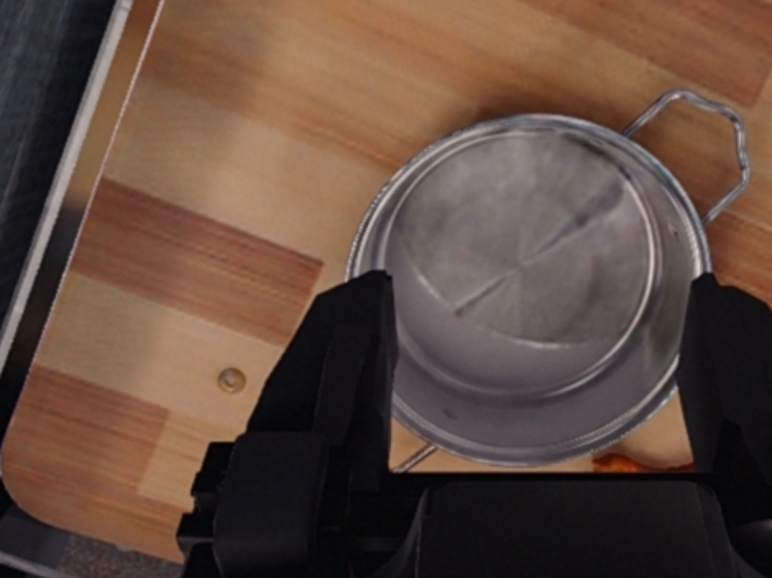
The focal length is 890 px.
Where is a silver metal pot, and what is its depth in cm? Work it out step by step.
Location: (524, 347)
Endpoints: (529, 113), (586, 456)
Apparent span = √((586 − 529)² + (456 − 113)²) = 348 px
Real span ≈ 9.8 cm
Depth = focal length × real span ÷ apparent span = 890 × 9.8 ÷ 348 = 25.1 cm
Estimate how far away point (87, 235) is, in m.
0.25
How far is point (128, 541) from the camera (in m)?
0.27
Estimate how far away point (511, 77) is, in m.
0.25
